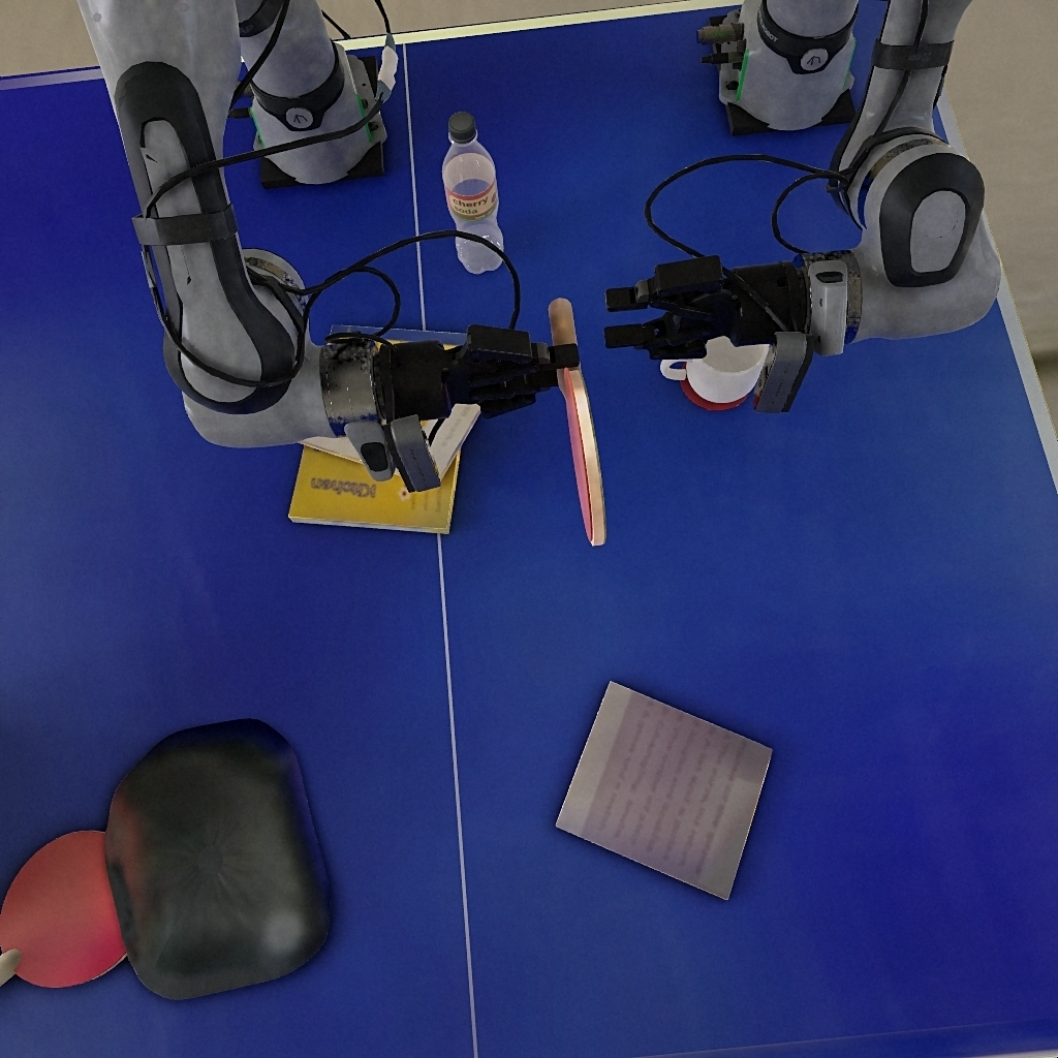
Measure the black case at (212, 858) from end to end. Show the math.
Physical size ≈ 27.8 cm
Edge pixels: (183, 729), (242, 986)
Size in pixels = √((242 - 183)² + (986 - 729)²) = 264 px
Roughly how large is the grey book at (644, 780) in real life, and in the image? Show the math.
Physical size ≈ 19.1 cm
Edge pixels: (582, 754), (751, 825)
Size in pixels = √((751 - 582)² + (825 - 754)²) = 183 px
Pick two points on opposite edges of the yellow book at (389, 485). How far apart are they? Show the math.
Physical size ≈ 19.5 cm
Edge pixels: (296, 478), (454, 490)
Size in pixels = √((454 - 296)² + (490 - 478)²) = 158 px
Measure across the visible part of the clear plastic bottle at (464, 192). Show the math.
Physical size ≈ 6.0 cm
Edge pixels: (446, 195), (496, 189)
Size in pixels = √((496 - 446)² + (195 - 189)²) = 50 px
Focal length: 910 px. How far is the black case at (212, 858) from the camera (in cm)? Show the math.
Distance from the camera = focal length · physical size / size in pixels = 910 · 27.8 / 264 = 95.8 cm
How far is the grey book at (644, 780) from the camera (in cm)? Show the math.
Distance from the camera = focal length · physical size / size in pixels = 910 · 19.1 / 183 = 95.0 cm
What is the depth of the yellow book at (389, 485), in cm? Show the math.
Distance from the camera = focal length · physical size / size in pixels = 910 · 19.5 / 158 = 112.3 cm
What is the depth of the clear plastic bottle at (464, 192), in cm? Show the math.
Distance from the camera = focal length · physical size / size in pixels = 910 · 6.0 / 50 = 109.2 cm
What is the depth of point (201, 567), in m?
1.095
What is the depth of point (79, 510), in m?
1.127
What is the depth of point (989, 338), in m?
1.147
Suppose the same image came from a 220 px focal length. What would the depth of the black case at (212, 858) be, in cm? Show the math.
Distance from the camera = focal length · physical size / size in pixels = 220 · 27.8 / 264 = 23.2 cm
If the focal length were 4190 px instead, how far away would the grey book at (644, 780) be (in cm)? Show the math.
Distance from the camera = focal length · physical size / size in pixels = 4190 · 19.1 / 183 = 437.3 cm
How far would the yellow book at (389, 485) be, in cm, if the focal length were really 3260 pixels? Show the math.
Distance from the camera = focal length · physical size / size in pixels = 3260 · 19.5 / 158 = 402.3 cm
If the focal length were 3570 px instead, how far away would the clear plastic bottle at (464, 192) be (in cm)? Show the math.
Distance from the camera = focal length · physical size / size in pixels = 3570 · 6.0 / 50 = 428.4 cm
